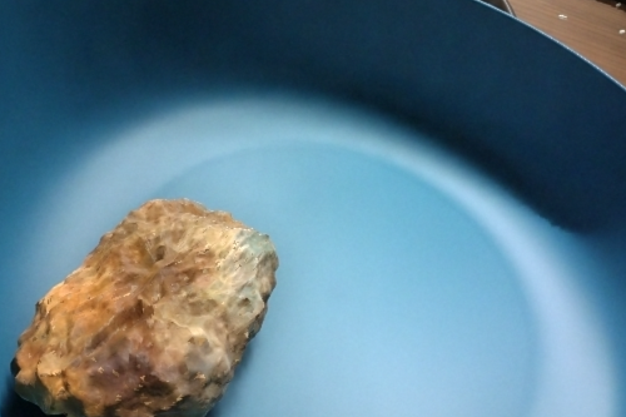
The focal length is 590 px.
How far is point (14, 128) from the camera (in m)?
0.146
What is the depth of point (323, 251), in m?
0.172
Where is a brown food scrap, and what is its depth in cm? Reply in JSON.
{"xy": [168, 266], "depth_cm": 12.8}
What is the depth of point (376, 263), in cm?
17.4
